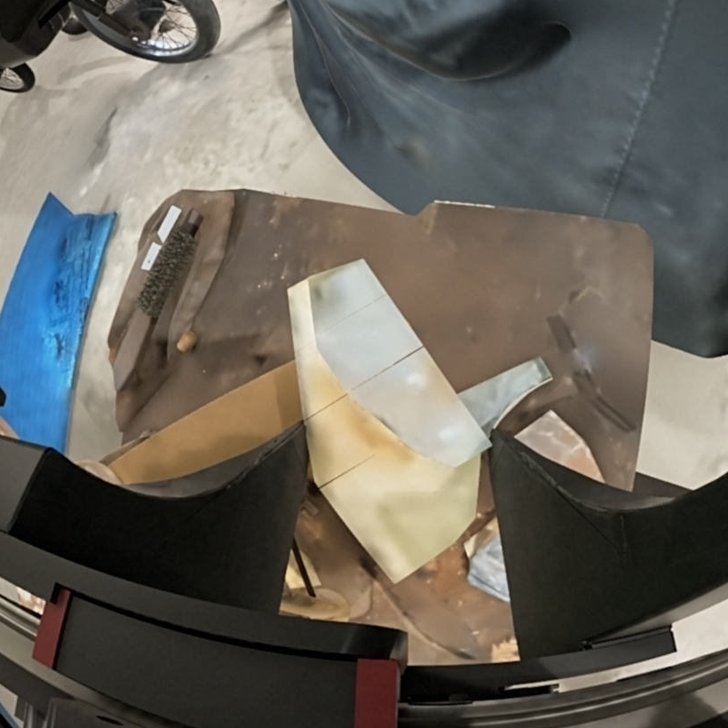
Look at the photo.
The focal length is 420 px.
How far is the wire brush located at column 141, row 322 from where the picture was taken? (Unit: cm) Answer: I'd say 37.1 cm.
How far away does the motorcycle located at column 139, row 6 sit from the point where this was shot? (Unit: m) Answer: About 0.721 m from the camera.
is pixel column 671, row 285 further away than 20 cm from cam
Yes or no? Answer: Yes
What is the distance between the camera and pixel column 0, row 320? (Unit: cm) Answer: 112.3 cm or so.
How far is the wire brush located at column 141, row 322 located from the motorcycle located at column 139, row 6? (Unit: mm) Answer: Just about 1036 mm.
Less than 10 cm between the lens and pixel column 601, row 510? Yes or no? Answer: Yes
